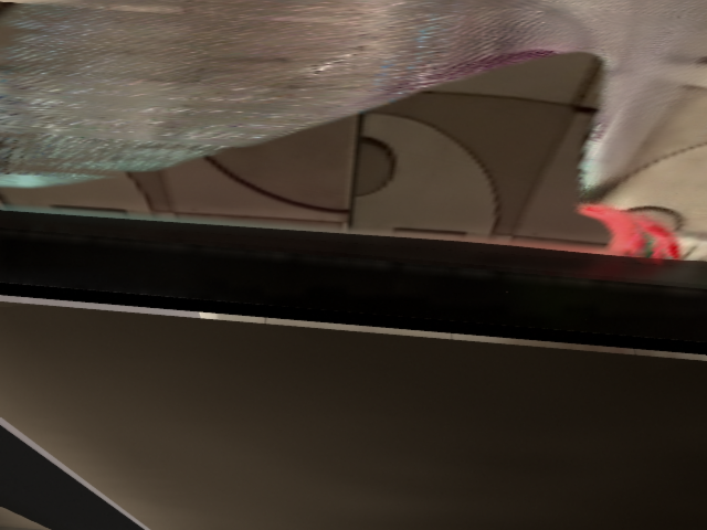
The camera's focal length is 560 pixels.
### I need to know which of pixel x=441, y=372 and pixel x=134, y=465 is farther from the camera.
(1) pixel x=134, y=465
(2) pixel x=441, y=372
1

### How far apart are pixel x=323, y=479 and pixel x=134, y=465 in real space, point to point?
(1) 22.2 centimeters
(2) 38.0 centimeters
1

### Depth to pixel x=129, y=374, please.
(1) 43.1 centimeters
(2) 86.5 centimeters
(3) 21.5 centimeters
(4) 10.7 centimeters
1

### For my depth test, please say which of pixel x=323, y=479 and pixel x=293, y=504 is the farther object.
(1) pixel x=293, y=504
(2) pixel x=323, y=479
1

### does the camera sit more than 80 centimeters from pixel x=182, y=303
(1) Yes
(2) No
2

